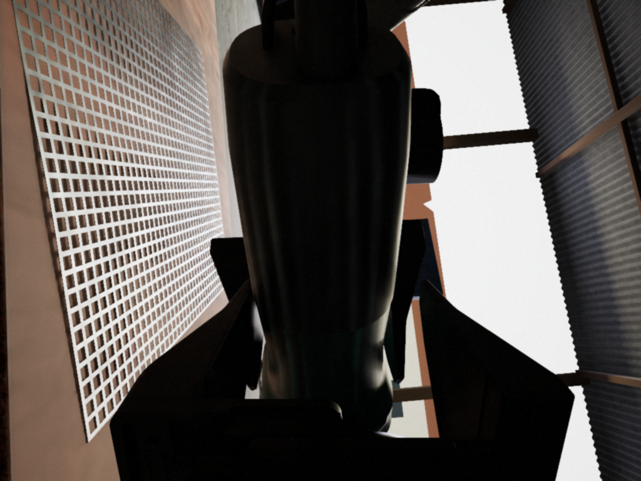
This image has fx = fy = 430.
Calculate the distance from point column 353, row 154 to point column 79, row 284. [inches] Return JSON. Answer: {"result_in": 11.1}
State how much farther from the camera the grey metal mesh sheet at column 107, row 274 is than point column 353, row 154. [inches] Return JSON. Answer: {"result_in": 9.8}
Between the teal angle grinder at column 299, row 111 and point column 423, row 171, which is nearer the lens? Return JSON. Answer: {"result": "teal angle grinder at column 299, row 111"}
